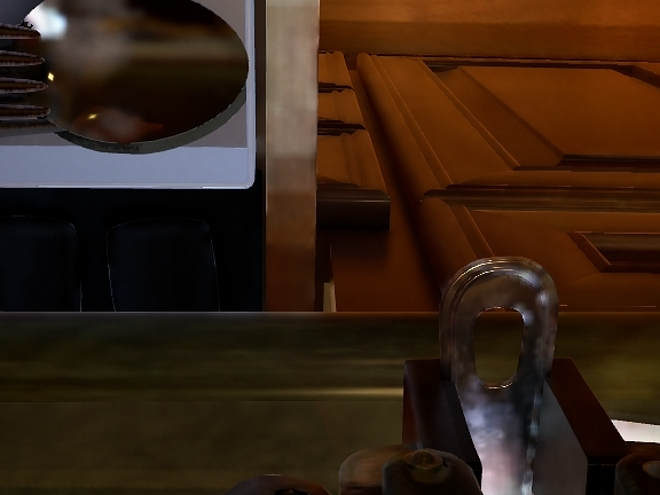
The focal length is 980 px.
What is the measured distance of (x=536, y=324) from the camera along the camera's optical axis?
0.507 feet

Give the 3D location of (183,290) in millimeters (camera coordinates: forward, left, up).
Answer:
(405, 60, -18)

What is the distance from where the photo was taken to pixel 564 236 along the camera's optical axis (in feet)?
1.31

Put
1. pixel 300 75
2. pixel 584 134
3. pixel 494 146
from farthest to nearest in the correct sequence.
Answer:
1. pixel 584 134
2. pixel 494 146
3. pixel 300 75

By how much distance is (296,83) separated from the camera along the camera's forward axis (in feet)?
1.07

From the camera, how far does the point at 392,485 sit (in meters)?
0.12

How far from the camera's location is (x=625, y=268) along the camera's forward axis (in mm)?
359

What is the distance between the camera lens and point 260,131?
0.40 metres

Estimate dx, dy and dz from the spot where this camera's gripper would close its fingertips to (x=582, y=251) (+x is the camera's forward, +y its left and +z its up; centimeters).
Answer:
(21.1, -7.2, 2.7)

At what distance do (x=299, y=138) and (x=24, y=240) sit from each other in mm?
135

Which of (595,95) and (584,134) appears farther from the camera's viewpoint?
(595,95)

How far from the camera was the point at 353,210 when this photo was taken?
18.16 inches

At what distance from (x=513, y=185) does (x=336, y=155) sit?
0.345ft

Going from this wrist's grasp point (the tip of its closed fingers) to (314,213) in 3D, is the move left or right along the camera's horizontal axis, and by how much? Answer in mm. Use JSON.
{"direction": "left", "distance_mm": 32}

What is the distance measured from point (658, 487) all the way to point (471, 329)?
0.04 metres

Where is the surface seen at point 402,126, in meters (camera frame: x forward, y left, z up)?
(0.618, -0.046, 0.076)

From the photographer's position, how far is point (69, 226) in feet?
1.31

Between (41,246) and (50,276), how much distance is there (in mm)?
13

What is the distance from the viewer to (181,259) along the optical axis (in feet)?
1.32

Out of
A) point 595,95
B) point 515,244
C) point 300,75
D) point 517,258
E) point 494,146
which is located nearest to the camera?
point 517,258

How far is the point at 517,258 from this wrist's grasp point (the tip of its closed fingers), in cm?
3.2

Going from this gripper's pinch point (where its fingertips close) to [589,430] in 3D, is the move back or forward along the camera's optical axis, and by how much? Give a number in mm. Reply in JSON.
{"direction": "back", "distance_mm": 30}

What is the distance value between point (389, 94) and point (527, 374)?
608 millimetres

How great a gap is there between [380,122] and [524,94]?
0.448 ft

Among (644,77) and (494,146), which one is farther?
(644,77)

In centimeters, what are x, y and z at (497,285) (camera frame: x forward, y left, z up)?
(15.3, -2.6, -0.6)

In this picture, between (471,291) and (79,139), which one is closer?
(471,291)
